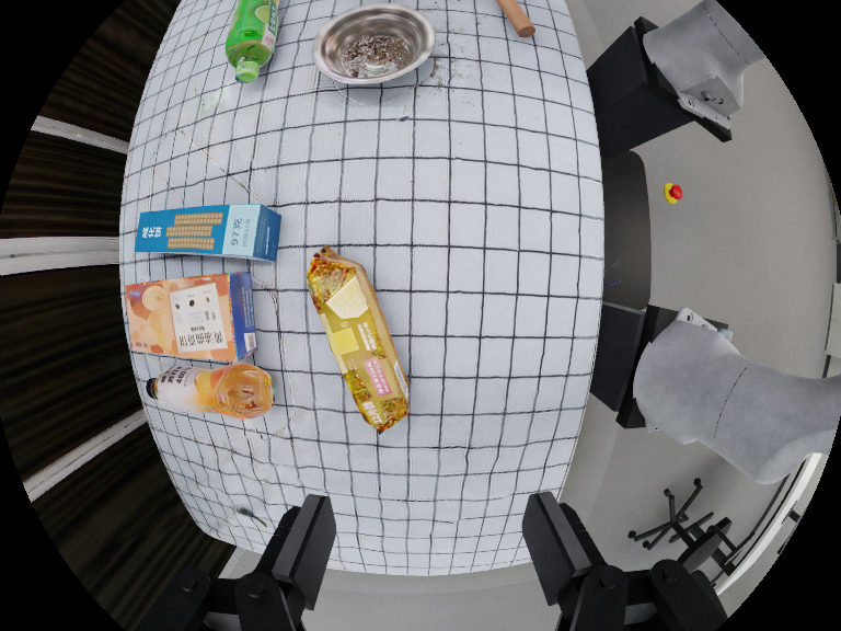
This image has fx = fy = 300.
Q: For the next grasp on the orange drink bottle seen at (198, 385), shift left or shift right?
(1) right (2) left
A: 2
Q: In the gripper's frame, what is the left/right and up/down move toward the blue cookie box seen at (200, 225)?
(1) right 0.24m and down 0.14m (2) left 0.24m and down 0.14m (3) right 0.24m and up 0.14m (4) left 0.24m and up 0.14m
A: 4
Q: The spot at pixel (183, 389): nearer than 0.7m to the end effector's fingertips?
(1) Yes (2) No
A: 1
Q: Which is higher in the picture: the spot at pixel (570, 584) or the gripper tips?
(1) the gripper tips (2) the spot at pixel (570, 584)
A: 1
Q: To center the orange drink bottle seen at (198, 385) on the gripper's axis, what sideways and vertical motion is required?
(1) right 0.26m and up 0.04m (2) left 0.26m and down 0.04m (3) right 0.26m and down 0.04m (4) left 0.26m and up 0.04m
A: 2
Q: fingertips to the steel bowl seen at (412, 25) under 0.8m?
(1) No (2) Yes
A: 2
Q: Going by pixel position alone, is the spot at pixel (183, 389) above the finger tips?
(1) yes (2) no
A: 1
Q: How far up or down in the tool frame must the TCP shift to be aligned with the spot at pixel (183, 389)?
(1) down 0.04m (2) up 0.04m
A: 1
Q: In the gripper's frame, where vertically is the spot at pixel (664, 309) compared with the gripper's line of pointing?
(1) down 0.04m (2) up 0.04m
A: 2
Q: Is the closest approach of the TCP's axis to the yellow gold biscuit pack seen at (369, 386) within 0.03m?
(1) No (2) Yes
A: 1
